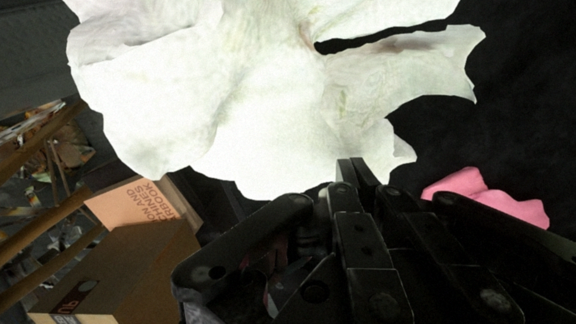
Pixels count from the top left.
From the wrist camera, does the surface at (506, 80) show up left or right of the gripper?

Hmm, right.

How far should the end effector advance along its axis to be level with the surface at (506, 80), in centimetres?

Close to 3.1 centimetres.

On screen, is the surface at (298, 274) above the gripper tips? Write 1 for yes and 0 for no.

0.

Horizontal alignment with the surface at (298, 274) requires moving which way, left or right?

The surface at (298, 274)? left.

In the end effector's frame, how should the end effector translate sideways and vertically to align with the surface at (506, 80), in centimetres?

You'd move 10.2 centimetres to the right and 4.8 centimetres up.

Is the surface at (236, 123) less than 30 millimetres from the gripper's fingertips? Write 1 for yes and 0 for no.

0

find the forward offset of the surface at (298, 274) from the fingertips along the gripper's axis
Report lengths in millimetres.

Around 82 millimetres to go.

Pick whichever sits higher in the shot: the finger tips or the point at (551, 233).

The finger tips are higher in the shot.

